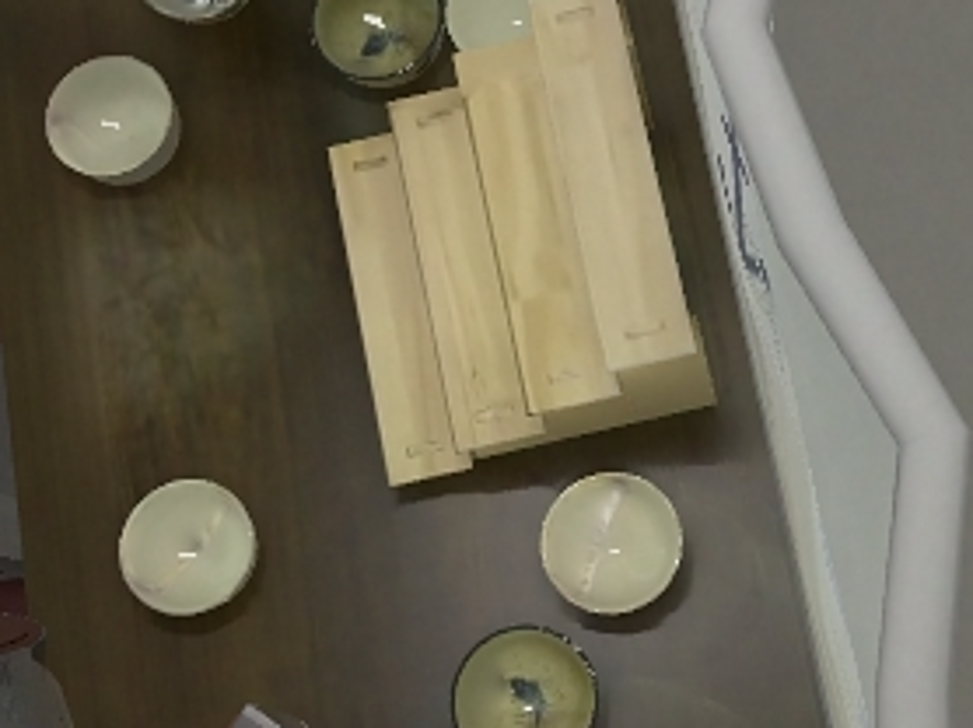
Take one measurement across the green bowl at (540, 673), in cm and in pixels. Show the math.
True size: about 11.2 cm
Edges: (452, 700), (598, 700)
Apparent size = 598 - 452 = 146 px
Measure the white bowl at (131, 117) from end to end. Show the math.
True size: about 11.7 cm
Edges: (46, 120), (178, 120)
Apparent size = 178 - 46 = 132 px
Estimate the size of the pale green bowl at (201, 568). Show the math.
True size: about 10.5 cm
Edges: (119, 547), (255, 547)
Apparent size = 255 - 119 = 136 px
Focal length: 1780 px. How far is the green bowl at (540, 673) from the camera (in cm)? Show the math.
Distance from the camera = focal length * true size / apparent size = 1780 * 11.2 / 146 = 136.5 cm
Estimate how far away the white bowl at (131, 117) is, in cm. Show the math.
Distance from the camera = focal length * true size / apparent size = 1780 * 11.7 / 132 = 157.8 cm
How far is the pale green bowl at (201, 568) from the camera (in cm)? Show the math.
Distance from the camera = focal length * true size / apparent size = 1780 * 10.5 / 136 = 137.4 cm
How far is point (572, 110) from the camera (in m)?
1.279
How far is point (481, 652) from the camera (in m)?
1.379
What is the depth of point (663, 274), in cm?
124.4
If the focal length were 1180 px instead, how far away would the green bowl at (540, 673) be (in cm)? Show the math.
Distance from the camera = focal length * true size / apparent size = 1180 * 11.2 / 146 = 90.5 cm
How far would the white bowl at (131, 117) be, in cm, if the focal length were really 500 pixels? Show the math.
Distance from the camera = focal length * true size / apparent size = 500 * 11.7 / 132 = 44.3 cm
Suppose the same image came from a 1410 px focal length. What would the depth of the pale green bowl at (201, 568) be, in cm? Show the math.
Distance from the camera = focal length * true size / apparent size = 1410 * 10.5 / 136 = 108.9 cm
